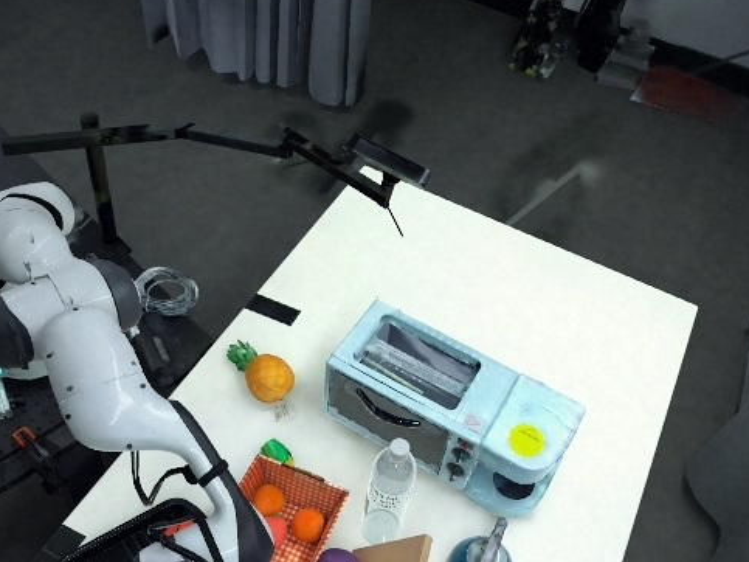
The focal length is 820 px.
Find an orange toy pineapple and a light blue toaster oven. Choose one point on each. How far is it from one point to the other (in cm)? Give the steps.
Orange toy pineapple: pixel (270, 370), depth ≈ 158.2 cm
Light blue toaster oven: pixel (506, 461), depth ≈ 141.3 cm
Difference across the image ≈ 46.5 cm
Depth difference = 158.2 - 141.3 = 16.9 cm
Straight-line distance = √(difference across the image² + depth difference²) = √(46.5² + 16.9²) = 49.5 cm
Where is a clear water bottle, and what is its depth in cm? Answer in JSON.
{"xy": [382, 489], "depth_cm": 131.6}
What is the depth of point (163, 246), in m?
2.85
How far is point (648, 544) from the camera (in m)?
2.42
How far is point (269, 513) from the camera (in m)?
1.43
